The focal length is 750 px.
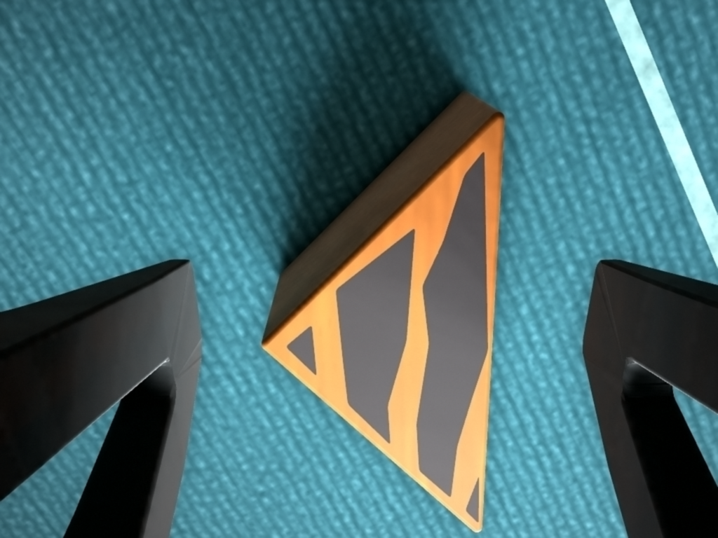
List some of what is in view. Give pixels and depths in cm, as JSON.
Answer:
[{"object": "orange striped triangle block", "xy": [424, 281], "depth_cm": 9.2}]

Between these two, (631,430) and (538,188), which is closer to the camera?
(631,430)

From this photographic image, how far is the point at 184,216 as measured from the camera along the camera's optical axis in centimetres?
11.7

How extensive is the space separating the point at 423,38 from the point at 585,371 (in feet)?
0.200

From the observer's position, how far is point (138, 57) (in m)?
0.109

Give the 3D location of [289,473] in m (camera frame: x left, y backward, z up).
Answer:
(0.012, -0.132, -0.036)

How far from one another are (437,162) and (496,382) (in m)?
0.050

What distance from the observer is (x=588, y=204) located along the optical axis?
0.117 metres

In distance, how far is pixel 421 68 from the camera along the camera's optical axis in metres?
0.110

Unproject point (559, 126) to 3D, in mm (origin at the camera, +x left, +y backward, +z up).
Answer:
(-30, -113, 22)

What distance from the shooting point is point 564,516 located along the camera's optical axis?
0.444 ft

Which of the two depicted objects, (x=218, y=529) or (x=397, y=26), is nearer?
(x=397, y=26)

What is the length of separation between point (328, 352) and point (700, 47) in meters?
0.071

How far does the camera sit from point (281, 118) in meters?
0.112

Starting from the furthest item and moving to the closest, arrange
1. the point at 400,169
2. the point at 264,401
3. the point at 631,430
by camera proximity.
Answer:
1. the point at 264,401
2. the point at 400,169
3. the point at 631,430

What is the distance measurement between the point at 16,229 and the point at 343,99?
0.055 m

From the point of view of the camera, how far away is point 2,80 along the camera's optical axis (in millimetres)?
110

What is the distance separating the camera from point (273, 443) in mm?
130
